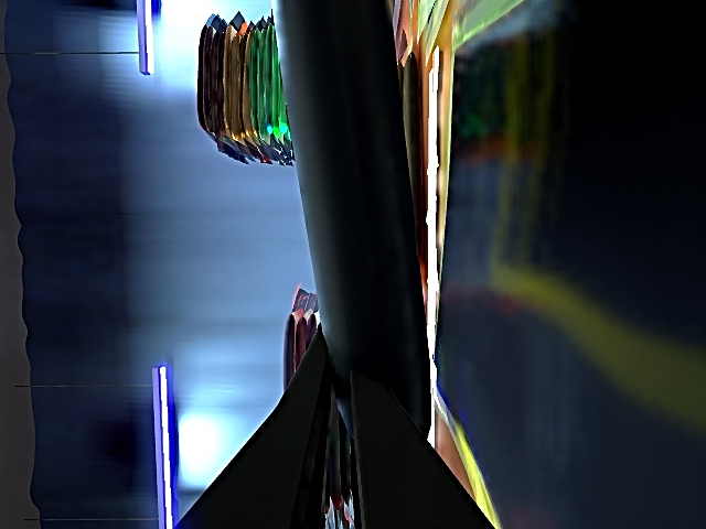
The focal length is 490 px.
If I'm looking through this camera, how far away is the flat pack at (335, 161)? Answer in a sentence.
From the lens, the flat pack at (335, 161) is about 3.5 in away.

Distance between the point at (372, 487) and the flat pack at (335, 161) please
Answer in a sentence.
The distance of the point at (372, 487) from the flat pack at (335, 161) is about 2.1 in.

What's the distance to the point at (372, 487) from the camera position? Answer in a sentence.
The point at (372, 487) lies at roughly 2.7 in from the camera.

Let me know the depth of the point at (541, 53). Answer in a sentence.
The z-distance from the camera to the point at (541, 53) is 7.6 in.

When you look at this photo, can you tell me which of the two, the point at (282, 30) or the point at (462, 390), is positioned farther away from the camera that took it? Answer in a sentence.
For the point at (282, 30) versus the point at (462, 390), the deeper object is the point at (462, 390).

